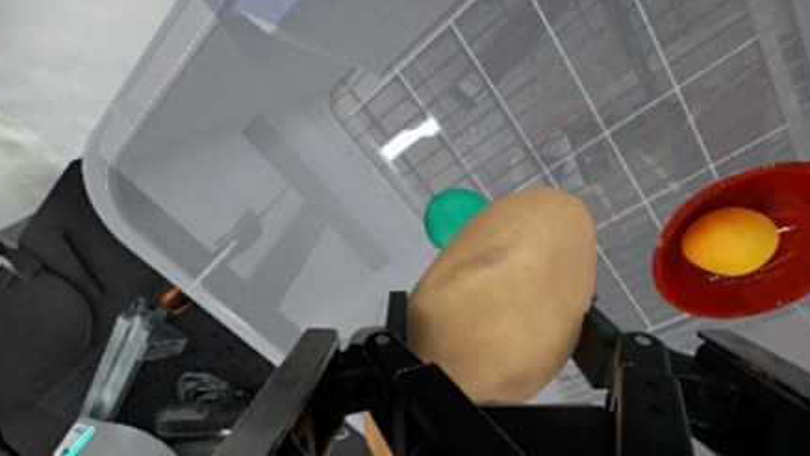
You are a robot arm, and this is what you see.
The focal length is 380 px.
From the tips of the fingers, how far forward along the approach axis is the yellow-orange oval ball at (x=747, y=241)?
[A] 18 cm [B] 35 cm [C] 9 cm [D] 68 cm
A

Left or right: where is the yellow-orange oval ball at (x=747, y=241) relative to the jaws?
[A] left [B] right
B

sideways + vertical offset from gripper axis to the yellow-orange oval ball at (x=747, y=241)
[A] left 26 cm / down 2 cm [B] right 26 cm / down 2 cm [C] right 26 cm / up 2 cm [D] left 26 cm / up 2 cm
B

